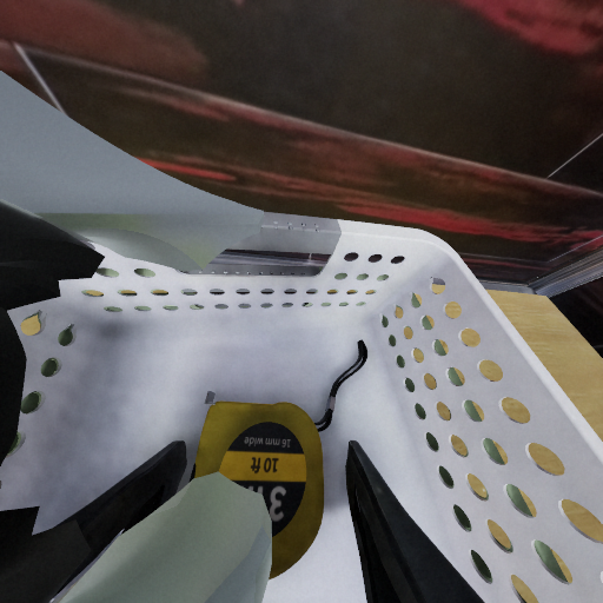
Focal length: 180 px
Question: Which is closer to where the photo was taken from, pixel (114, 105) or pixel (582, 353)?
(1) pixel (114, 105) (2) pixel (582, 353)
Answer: (1)

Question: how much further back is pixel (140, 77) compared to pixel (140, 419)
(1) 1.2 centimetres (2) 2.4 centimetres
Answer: (2)

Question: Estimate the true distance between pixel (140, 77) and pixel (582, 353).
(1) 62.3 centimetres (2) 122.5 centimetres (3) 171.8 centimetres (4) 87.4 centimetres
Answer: (1)

